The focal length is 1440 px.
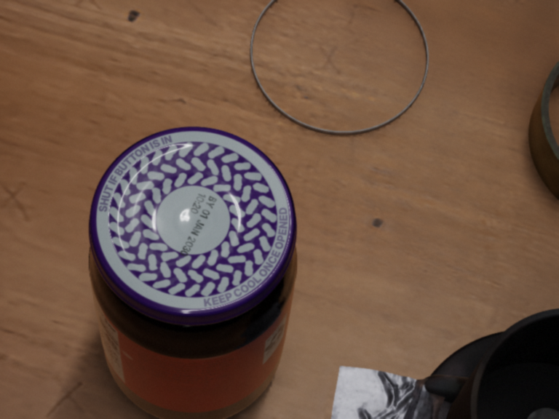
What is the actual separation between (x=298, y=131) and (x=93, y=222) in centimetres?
18.1

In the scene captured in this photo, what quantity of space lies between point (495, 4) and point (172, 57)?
0.487 ft

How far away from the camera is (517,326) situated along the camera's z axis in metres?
0.519

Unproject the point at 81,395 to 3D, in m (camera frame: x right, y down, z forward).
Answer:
(-0.078, 0.074, 0.572)

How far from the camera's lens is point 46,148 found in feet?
2.011

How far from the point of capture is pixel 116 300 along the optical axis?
471 mm

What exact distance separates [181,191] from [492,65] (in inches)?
8.76

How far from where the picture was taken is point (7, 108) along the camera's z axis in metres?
0.619

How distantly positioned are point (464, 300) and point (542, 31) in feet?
0.445

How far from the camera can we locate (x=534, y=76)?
0.639m

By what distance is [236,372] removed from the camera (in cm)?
50.8

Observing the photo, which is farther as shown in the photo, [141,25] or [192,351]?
[141,25]

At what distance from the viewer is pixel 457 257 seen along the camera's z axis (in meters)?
0.603

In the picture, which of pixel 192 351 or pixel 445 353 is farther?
pixel 445 353

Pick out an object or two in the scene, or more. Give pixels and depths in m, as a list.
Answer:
- thin ring (370,129): 0.622 m
- wide ring (549,161): 0.604 m

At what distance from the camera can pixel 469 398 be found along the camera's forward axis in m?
0.510

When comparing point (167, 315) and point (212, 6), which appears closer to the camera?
point (167, 315)

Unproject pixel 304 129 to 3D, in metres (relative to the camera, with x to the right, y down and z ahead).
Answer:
(0.011, -0.035, 0.623)
